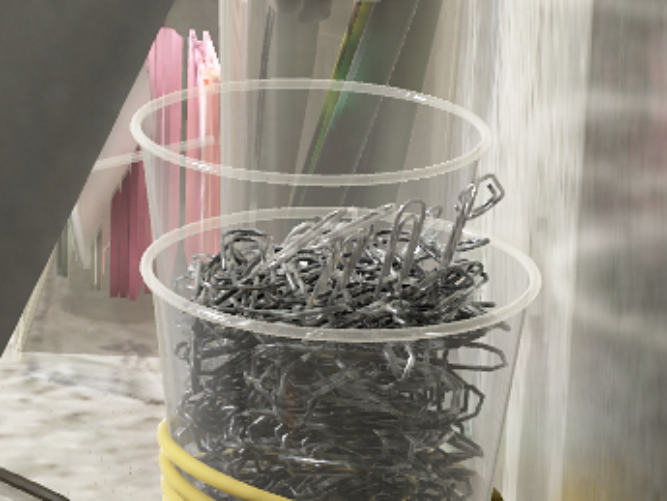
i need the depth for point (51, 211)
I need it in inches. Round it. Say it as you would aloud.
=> nineteen inches
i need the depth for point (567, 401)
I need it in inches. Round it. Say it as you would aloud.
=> twenty inches
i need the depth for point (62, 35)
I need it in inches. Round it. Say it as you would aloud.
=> fifteen inches
